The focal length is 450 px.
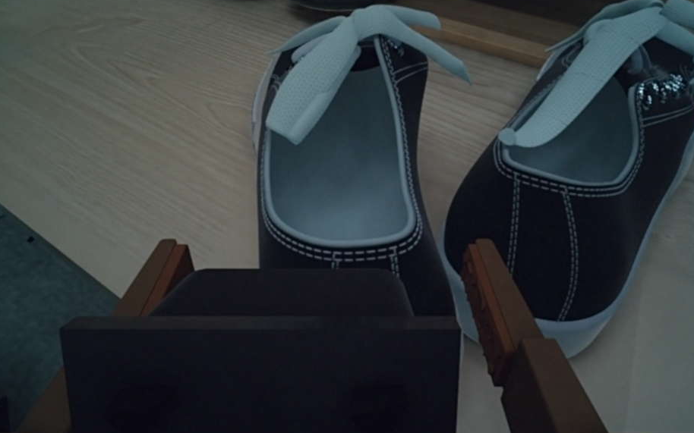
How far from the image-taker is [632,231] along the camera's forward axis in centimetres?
15.9

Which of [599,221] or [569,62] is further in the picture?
[569,62]

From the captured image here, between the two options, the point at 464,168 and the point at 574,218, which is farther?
the point at 464,168

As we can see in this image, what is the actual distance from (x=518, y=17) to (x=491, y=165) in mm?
287

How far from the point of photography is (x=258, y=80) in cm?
31.9

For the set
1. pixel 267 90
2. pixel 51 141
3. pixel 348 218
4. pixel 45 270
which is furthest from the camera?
pixel 45 270

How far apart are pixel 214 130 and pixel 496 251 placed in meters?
0.21

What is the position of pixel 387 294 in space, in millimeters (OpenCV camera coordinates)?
(4, 7, 40)

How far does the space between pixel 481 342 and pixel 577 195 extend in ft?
0.18

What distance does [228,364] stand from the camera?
0.03 meters

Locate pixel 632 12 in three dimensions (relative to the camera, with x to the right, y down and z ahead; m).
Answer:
(0.125, -0.089, 0.195)

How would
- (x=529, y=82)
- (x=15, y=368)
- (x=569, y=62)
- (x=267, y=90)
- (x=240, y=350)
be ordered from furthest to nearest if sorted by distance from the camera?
1. (x=15, y=368)
2. (x=529, y=82)
3. (x=267, y=90)
4. (x=569, y=62)
5. (x=240, y=350)

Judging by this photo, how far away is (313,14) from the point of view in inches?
15.62

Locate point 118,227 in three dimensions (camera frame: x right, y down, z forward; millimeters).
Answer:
(-113, 5, 223)

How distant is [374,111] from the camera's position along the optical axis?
0.23 metres

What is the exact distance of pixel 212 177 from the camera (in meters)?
0.25

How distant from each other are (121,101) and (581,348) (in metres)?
0.30

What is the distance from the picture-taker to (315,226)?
0.18m

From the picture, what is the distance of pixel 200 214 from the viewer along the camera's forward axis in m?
0.23

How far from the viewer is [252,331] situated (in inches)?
1.20

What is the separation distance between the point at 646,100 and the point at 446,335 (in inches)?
6.62

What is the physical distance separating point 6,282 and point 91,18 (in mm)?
1062

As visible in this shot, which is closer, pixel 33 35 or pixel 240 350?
pixel 240 350
